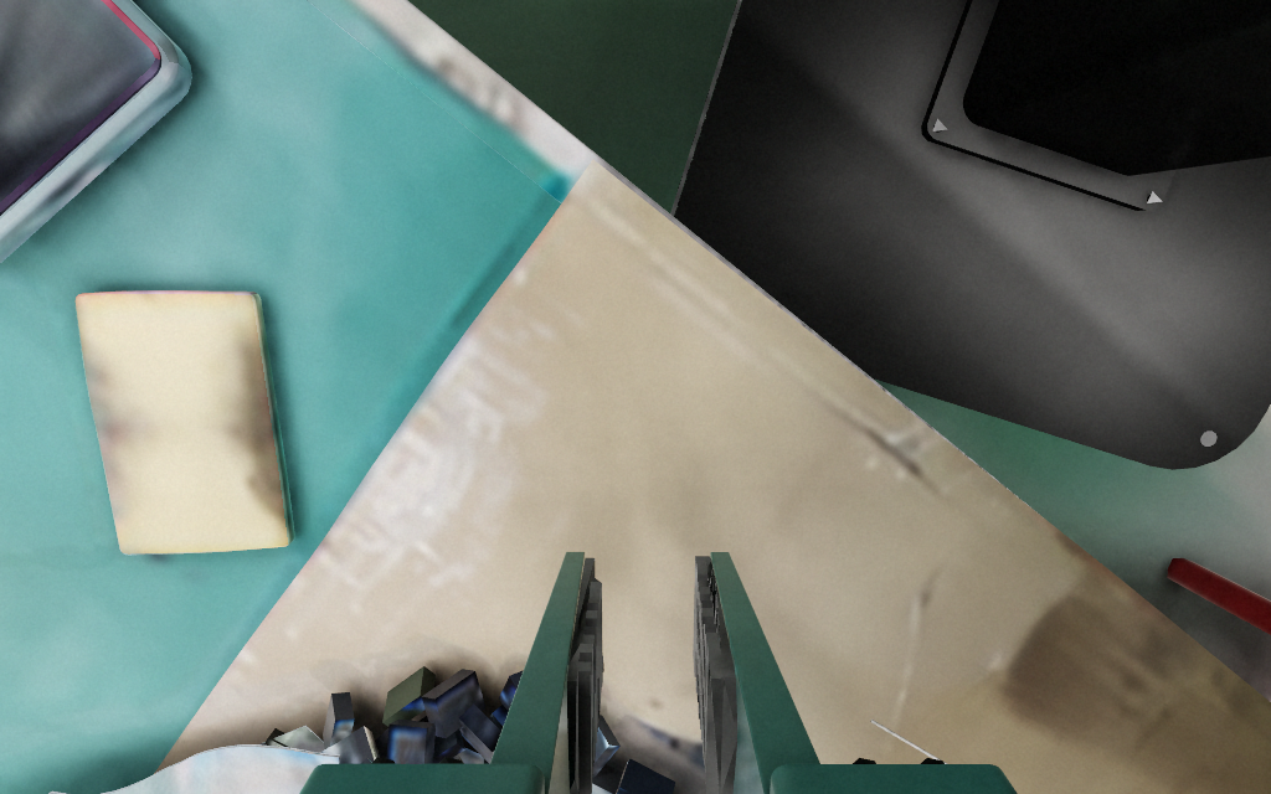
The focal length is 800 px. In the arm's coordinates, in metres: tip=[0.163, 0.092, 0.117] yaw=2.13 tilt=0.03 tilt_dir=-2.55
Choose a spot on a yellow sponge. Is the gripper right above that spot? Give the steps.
Yellow sponge: pixel (163, 465)
Going straight down, the gripper lands at: (645, 557)
Gap right in the picture ≈ -0.116 m
Gap up in the picture ≈ 0.023 m
Picture right, in the arm's axes = (cos(yaw), sin(yaw)) = (cos(2.13), sin(2.13)) = (-0.531, 0.848)
Picture up, in the arm's axes = (-sin(yaw), cos(yaw)) = (-0.848, -0.531)
Move = gap right × picture right + gap up × picture up = -0.116 × (-0.531, 0.848) + 0.023 × (-0.848, -0.531) = (0.042, -0.111) m
Target = tip + move = (0.163, 0.092) + (0.042, -0.111) = (0.205, -0.019) m
Length of the move = √(0.042² + (-0.111)²) = 0.119 m
Lined up (within 0.02 m)? 0.119 ≥ 0.02, so no
